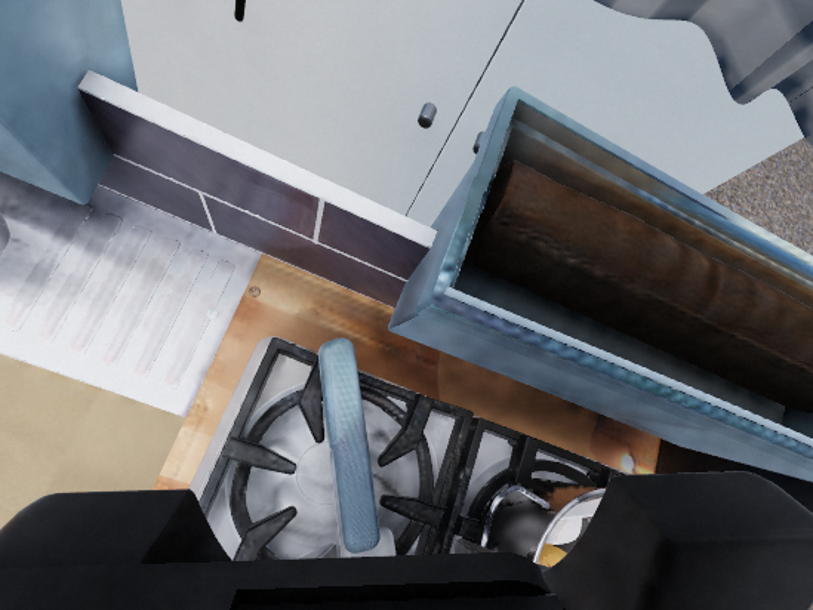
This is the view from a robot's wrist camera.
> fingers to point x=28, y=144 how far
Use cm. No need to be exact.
21 cm.
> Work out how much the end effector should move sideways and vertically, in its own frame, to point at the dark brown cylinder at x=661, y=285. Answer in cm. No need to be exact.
10 cm right and 9 cm up.
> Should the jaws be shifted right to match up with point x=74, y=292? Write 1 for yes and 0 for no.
0
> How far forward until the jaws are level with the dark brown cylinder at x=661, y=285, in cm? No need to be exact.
4 cm.
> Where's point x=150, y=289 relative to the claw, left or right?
Left.
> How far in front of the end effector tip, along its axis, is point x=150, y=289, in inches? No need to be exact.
5 in.
